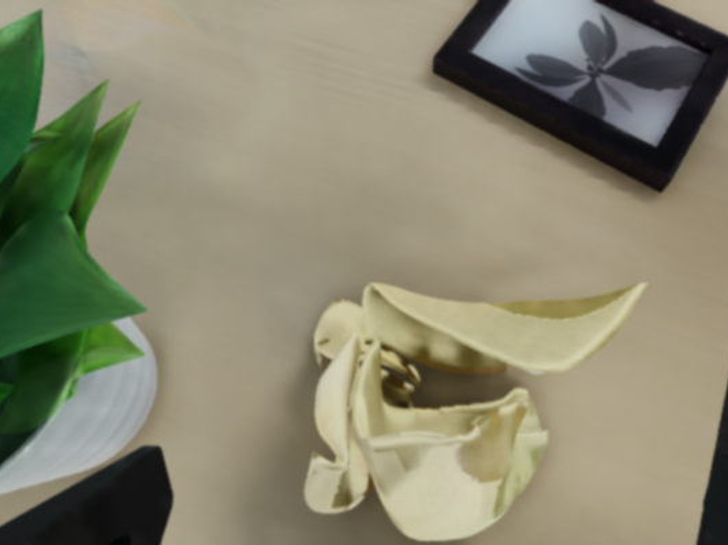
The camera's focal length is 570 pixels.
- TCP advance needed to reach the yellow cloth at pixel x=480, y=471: 6.2 centimeters
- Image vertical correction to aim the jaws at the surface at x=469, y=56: up
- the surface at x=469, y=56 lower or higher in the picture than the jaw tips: higher
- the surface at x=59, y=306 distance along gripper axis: 4.9 centimeters
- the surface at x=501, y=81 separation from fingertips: 27.4 centimeters
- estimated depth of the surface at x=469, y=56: 33.6 centimeters
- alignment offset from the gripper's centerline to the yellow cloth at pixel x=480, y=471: 1.6 centimeters right, 6.0 centimeters down
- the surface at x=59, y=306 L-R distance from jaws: 9.7 centimeters left
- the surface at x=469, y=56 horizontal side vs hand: right
